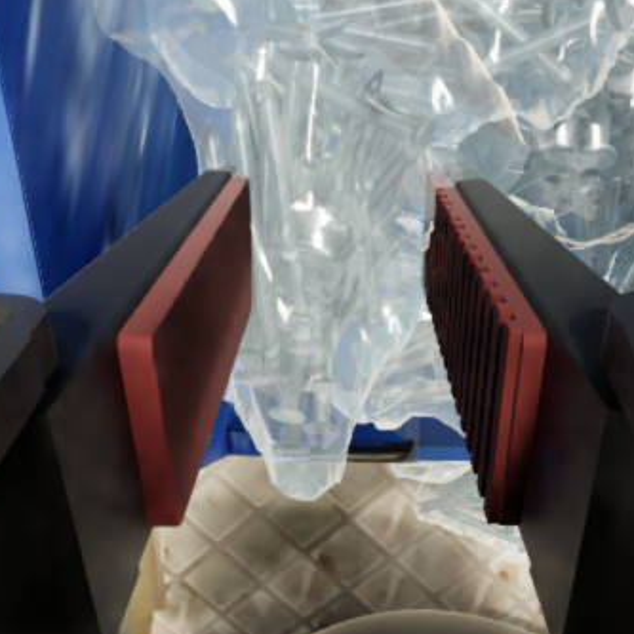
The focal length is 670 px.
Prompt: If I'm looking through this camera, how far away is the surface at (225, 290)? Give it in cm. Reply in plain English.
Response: About 9.2 cm from the camera.

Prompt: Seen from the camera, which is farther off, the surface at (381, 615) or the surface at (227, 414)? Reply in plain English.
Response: That would be the surface at (381, 615).

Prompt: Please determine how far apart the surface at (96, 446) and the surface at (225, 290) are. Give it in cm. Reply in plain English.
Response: Best guess: 4.2 cm.

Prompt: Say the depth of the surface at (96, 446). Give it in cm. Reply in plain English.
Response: Close to 5.2 cm.

